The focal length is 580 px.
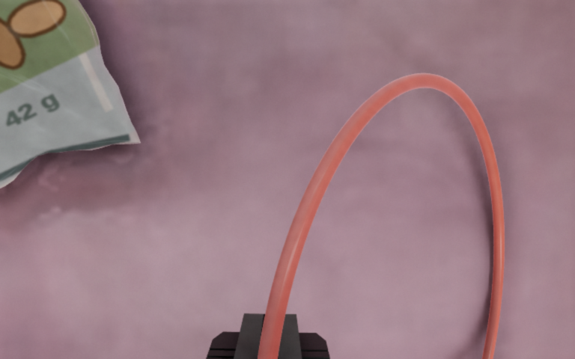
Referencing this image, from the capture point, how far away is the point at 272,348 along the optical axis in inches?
4.32

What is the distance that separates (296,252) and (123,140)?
0.112 meters

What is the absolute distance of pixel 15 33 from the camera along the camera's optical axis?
0.188 m

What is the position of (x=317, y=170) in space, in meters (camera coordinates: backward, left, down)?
(-0.121, -0.006, -0.002)

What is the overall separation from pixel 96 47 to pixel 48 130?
0.111 ft

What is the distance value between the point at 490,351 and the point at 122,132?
0.159 meters

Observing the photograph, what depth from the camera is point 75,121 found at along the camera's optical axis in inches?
7.81

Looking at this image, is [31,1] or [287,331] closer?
[287,331]

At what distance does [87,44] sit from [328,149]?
114 millimetres

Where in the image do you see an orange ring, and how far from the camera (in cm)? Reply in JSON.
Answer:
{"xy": [277, 320], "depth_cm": 11.0}

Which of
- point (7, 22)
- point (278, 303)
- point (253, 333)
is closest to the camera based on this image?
point (278, 303)

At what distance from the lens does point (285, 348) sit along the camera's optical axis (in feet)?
0.412

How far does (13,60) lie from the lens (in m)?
0.191

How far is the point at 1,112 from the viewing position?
0.632ft

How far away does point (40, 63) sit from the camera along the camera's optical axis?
7.59 inches

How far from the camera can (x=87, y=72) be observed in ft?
0.643

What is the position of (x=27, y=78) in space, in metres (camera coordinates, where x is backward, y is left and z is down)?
(-0.193, 0.087, -0.034)

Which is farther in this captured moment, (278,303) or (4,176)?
(4,176)
